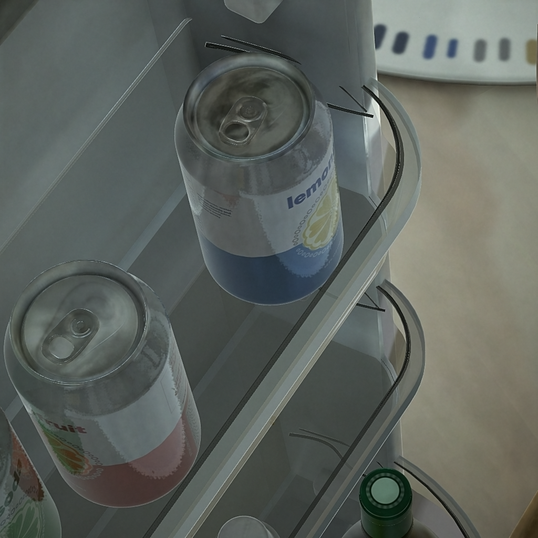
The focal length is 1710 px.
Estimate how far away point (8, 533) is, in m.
0.667
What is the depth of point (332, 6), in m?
0.690
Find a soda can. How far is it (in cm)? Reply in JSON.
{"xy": [131, 441], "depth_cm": 67.9}
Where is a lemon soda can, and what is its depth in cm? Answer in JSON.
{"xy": [244, 120], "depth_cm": 69.8}
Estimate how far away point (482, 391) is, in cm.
193.3
